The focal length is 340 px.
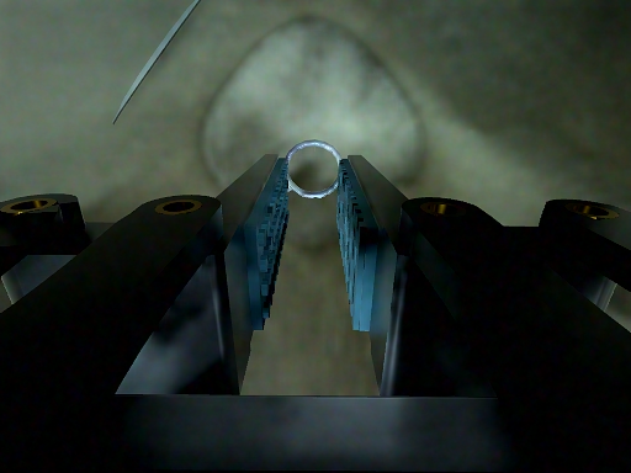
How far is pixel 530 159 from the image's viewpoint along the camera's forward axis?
82 mm

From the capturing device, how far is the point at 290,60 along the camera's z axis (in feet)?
0.517

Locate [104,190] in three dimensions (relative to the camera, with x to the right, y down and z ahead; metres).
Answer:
(-0.061, -0.013, 0.098)

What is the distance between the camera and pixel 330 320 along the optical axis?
13.6cm

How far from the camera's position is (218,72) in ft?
0.458

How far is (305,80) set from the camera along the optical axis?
0.528 feet

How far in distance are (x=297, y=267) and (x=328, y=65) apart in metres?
0.098

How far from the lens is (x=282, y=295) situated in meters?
0.150

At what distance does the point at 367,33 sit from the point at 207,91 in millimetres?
71

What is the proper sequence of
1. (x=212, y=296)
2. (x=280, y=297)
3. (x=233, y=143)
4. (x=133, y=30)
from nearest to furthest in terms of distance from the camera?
(x=212, y=296), (x=133, y=30), (x=280, y=297), (x=233, y=143)

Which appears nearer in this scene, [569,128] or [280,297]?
[569,128]

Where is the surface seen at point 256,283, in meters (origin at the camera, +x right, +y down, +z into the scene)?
(-0.010, 0.009, 0.061)

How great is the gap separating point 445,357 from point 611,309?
3.9 centimetres

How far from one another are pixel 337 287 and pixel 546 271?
0.126 m

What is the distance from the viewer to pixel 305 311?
14.4 centimetres

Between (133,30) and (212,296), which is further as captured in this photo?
(133,30)

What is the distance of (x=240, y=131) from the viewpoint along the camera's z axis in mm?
171
